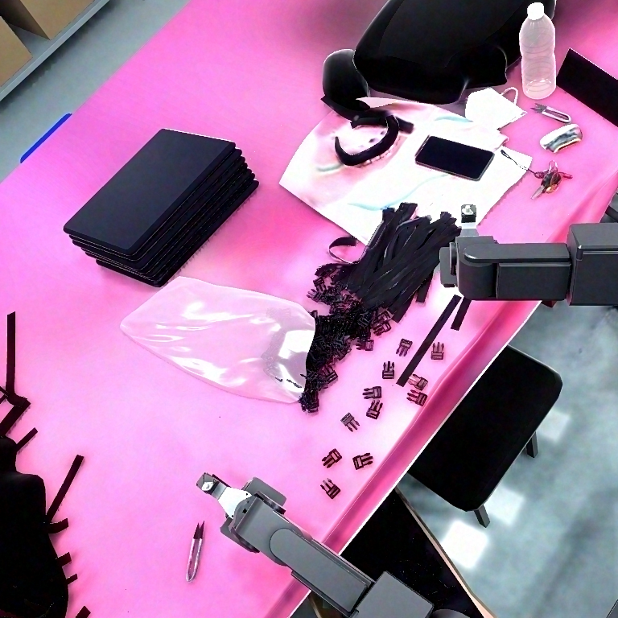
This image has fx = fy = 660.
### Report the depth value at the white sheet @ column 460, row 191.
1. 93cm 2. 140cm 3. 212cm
2. 140cm

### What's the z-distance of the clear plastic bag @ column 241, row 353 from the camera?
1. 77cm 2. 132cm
2. 132cm

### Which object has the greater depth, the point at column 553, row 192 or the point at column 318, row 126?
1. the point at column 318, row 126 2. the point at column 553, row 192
1. the point at column 318, row 126

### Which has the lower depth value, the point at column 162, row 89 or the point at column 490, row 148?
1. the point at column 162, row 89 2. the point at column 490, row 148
2. the point at column 490, row 148

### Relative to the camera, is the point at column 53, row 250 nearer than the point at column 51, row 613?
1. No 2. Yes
1. No

